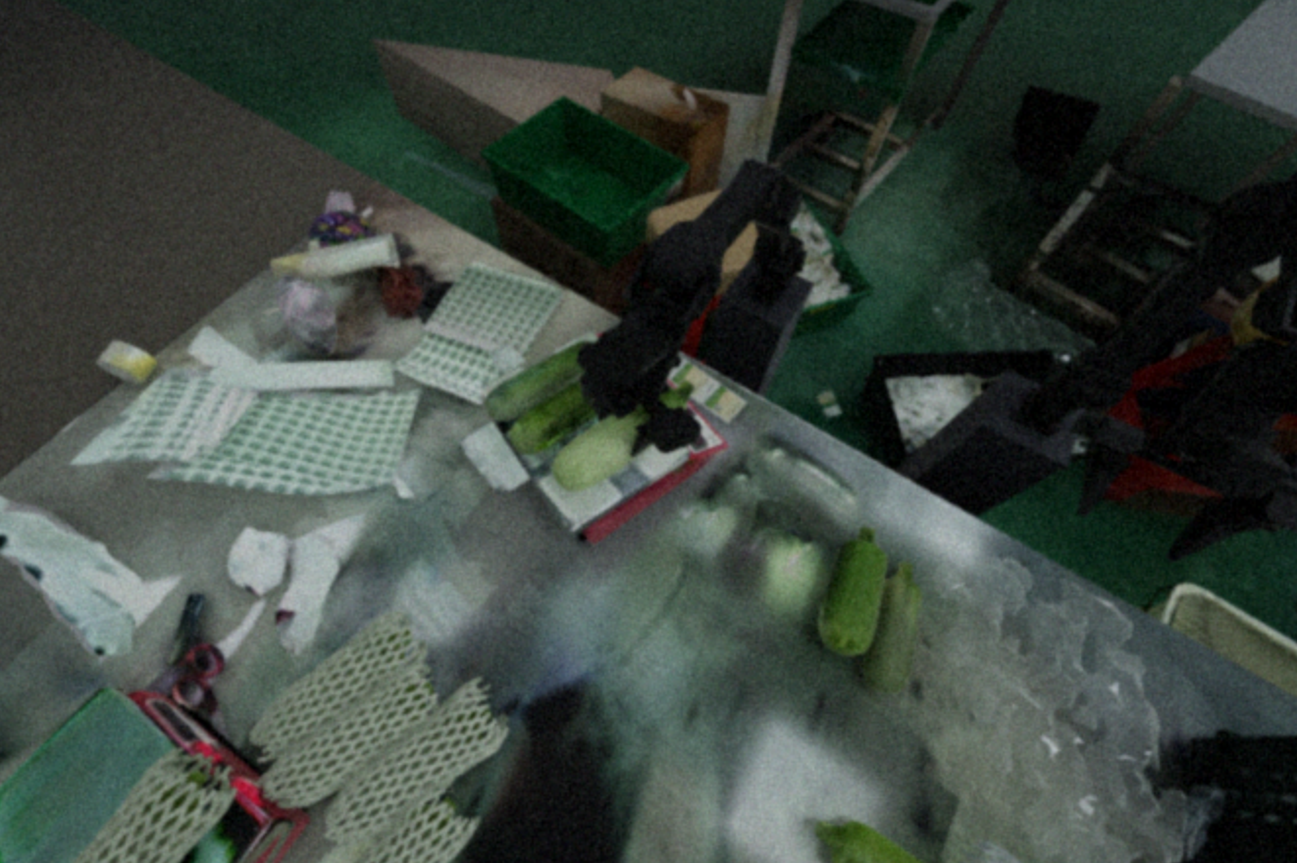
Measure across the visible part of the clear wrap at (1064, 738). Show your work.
True span ≈ 22.5 cm
Edges: (997, 769), (1148, 702)
Apparent span = sqrt((1148 - 997)^2 + (769 - 702)^2) = 165 px
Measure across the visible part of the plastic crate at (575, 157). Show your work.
True span ≈ 41.3 cm
Edges: (545, 228), (614, 123)
Apparent span = sqrt((614 - 545)^2 + (228 - 123)^2) = 126 px
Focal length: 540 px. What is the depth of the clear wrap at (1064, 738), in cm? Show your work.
Distance from the camera = focal length * true span / apparent span = 540 * 22.5 / 165 = 73.6 cm
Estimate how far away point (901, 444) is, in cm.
158.5
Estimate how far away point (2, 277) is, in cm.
115.1
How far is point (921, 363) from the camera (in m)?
1.758
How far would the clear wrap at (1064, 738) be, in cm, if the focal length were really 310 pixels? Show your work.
Distance from the camera = focal length * true span / apparent span = 310 * 22.5 / 165 = 42.3 cm
